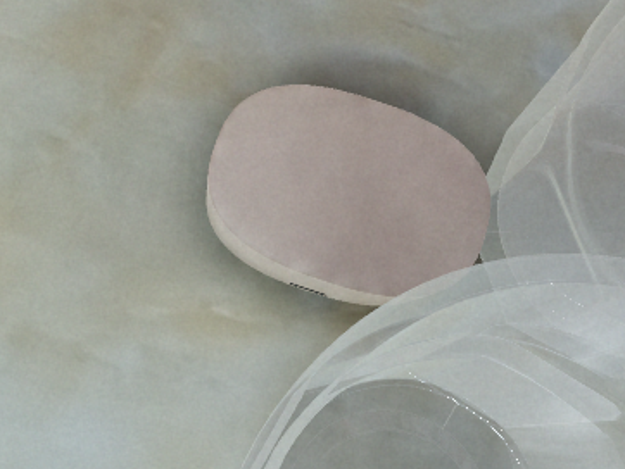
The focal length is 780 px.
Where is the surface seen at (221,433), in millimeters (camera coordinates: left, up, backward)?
(20, -43, -169)

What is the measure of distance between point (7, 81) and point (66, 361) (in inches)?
2.66

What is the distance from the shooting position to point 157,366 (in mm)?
170

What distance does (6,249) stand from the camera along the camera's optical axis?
0.555 ft

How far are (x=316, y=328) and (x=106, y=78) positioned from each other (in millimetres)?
77

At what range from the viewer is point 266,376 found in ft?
0.568

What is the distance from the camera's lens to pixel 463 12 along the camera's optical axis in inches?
7.86

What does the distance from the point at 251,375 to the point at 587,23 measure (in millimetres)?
123

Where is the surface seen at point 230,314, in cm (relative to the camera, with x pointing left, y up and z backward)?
(1.9, -1.8, -17.5)

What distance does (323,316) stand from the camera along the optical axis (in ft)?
0.584

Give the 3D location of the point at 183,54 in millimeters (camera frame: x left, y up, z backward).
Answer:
(31, 44, -186)

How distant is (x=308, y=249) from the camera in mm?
155

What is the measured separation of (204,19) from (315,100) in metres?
0.046

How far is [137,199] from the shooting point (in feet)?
0.579

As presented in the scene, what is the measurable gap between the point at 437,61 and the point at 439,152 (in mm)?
43

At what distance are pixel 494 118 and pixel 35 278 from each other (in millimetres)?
116

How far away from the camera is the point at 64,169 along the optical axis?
0.574ft

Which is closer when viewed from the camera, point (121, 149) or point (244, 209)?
point (244, 209)

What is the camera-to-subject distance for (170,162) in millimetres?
179
